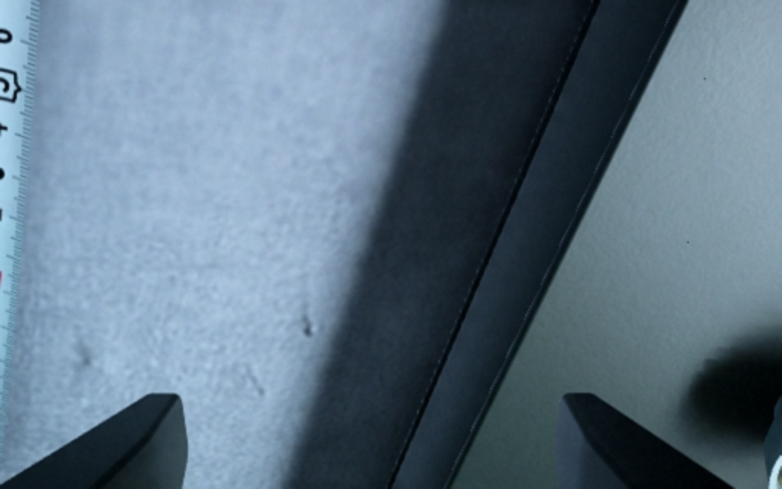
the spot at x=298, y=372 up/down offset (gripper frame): Down: 7 centimetres
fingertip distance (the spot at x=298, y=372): 12 centimetres
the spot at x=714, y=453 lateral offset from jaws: Right: 8 centimetres
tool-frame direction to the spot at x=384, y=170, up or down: Down
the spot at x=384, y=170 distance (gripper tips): 10 centimetres
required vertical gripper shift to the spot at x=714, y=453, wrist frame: Down: 8 centimetres
